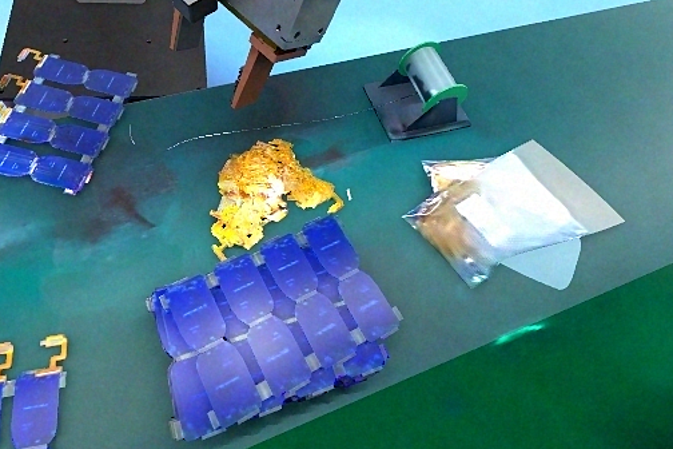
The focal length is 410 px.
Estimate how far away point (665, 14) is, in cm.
68.0
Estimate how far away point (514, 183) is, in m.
0.470
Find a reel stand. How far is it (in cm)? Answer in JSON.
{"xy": [431, 76], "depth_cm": 46.4}
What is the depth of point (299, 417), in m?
0.351
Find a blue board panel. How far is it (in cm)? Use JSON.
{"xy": [321, 332], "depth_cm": 32.9}
